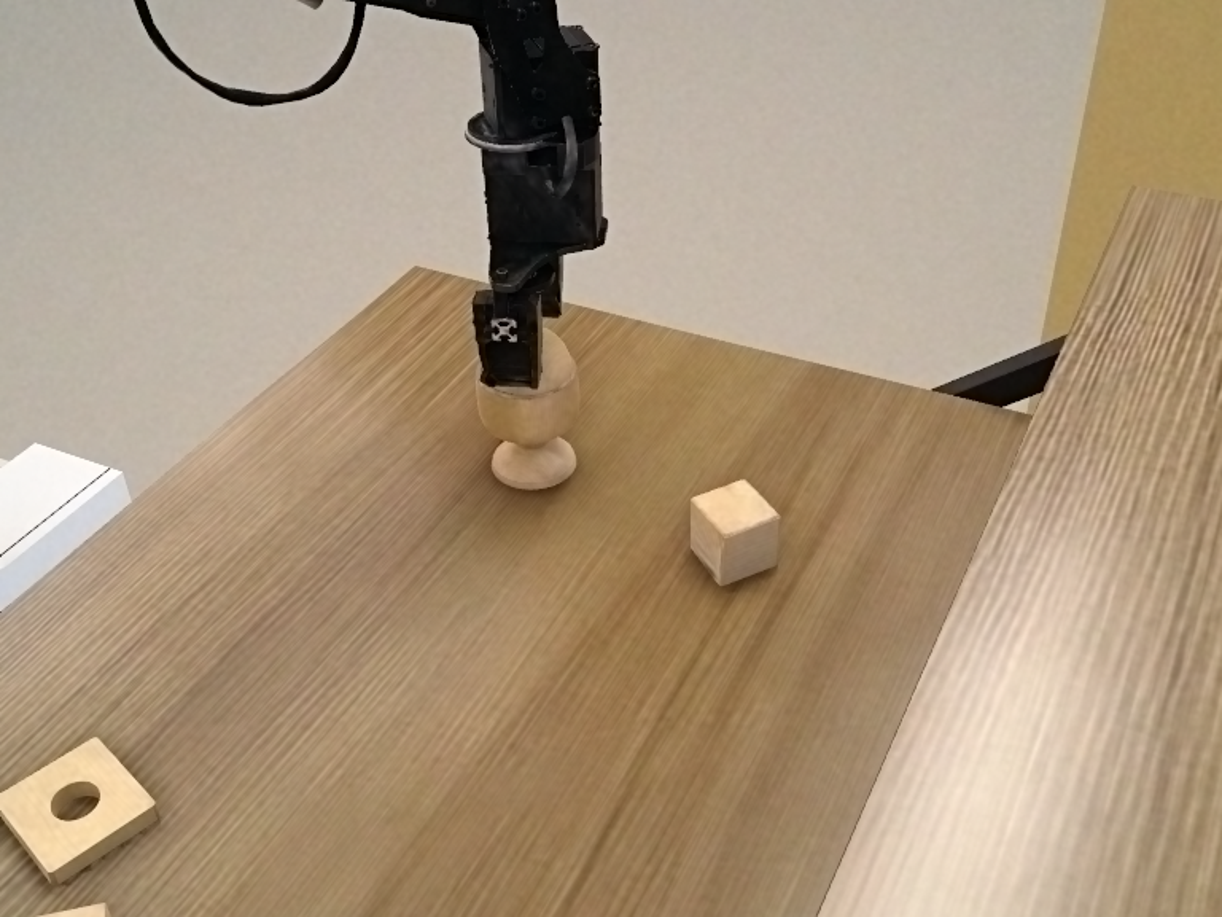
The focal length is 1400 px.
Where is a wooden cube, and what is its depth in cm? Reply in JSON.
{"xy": [743, 543], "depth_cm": 61.0}
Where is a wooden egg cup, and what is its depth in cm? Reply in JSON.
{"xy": [517, 460], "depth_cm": 67.8}
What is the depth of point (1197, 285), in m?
0.556
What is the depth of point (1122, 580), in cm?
42.3
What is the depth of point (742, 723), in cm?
55.7
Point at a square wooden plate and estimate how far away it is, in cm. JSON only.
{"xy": [126, 809], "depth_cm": 52.0}
